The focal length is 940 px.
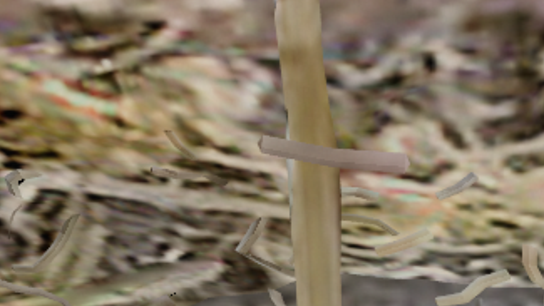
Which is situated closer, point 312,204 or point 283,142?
point 283,142

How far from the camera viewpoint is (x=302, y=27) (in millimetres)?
138

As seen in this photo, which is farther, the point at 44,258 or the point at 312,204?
the point at 44,258

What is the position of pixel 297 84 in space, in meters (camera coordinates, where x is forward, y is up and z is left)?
(0.141, 0.010, -0.004)

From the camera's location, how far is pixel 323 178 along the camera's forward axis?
145 mm

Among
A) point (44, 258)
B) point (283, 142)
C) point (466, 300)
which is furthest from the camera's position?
point (44, 258)

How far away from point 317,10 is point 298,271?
0.142ft

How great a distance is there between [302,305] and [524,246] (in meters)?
0.053

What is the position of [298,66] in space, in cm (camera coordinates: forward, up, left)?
(14.0, 1.3, -0.4)

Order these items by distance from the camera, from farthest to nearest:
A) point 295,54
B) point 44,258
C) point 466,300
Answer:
1. point 44,258
2. point 466,300
3. point 295,54

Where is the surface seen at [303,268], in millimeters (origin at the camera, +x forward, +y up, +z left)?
(153, -19, -5)

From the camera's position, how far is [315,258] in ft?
0.498

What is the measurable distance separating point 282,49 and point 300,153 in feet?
0.287

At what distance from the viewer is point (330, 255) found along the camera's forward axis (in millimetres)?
151

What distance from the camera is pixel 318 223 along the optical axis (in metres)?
0.148

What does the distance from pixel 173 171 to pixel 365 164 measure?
6.10 inches

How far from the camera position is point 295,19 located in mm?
138

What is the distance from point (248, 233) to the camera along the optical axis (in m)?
0.223

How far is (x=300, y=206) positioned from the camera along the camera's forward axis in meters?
0.148

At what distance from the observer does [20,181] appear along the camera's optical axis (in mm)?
215

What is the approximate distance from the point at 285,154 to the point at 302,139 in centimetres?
8.8

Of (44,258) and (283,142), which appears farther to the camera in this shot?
(44,258)
